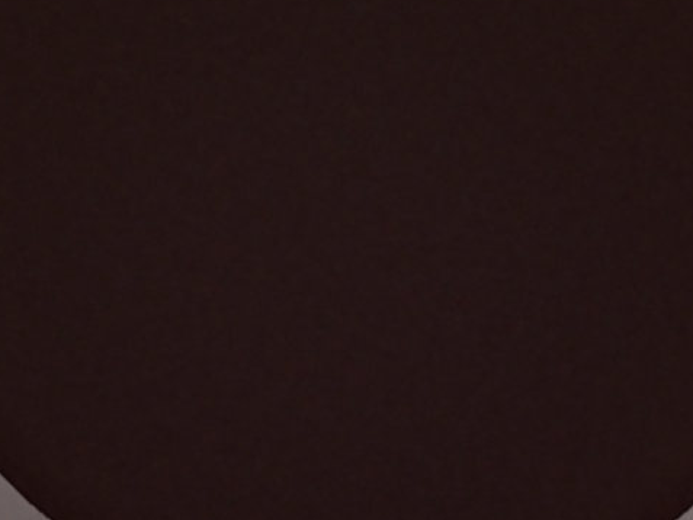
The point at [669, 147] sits 1.8 centimeters from the camera.
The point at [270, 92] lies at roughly 1.8 centimeters from the camera.
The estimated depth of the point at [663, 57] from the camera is 1.8 centimeters.
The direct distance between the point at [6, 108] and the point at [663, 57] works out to 0.9 centimeters.
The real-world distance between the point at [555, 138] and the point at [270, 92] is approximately 0.4 centimeters.
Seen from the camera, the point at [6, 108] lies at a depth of 1.9 centimeters.
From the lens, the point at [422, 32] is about 1.8 centimeters away.
